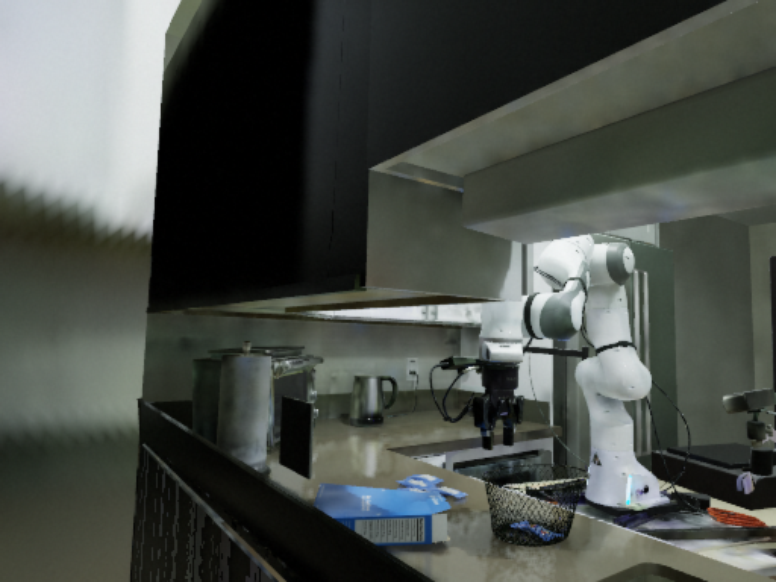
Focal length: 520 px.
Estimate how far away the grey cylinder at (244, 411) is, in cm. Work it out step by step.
Physical size ≈ 12.6 cm
Edge pixels: (218, 410), (267, 413)
Size in pixels = √((267 − 218)² + (413 − 410)²) = 49 px
Distance = focal length × physical size / size in pixels = 520 × 12.6 / 49 = 133.7 cm
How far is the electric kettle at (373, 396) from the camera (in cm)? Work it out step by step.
Physical size ≈ 18.5 cm
Edge pixels: (351, 396), (396, 396)
Size in pixels = 396 − 351 = 45 px
Distance = focal length × physical size / size in pixels = 520 × 18.5 / 45 = 213.8 cm
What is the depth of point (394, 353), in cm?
254.9
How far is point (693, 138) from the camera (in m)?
0.496
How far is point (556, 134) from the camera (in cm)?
60.8
